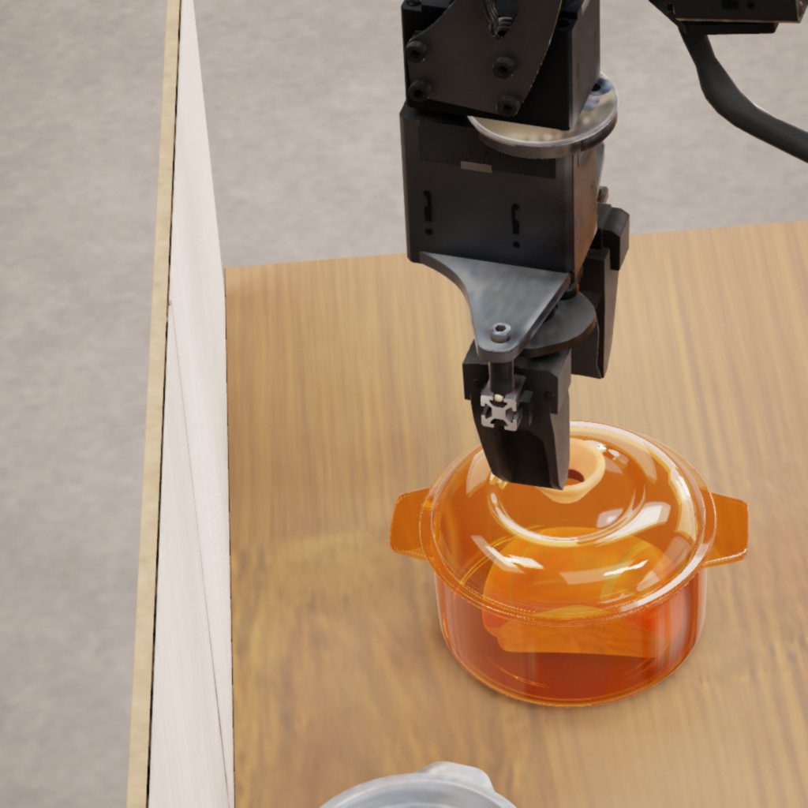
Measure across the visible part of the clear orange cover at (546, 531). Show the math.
Actual span ~ 8.8 cm
Opposite edges: (428, 563), (708, 489)
Span in the image = sqrt((708 - 428)**2 + (563 - 489)**2) = 290 px
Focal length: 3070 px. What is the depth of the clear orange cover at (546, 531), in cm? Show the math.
Depth = focal length * actual span / span in the image = 3070 * 8.8 / 290 = 93.2 cm
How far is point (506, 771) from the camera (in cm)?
88.9
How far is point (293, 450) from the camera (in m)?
1.002
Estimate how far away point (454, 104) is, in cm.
79.9
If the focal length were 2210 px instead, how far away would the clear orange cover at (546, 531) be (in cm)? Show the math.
Depth = focal length * actual span / span in the image = 2210 * 8.8 / 290 = 67.1 cm
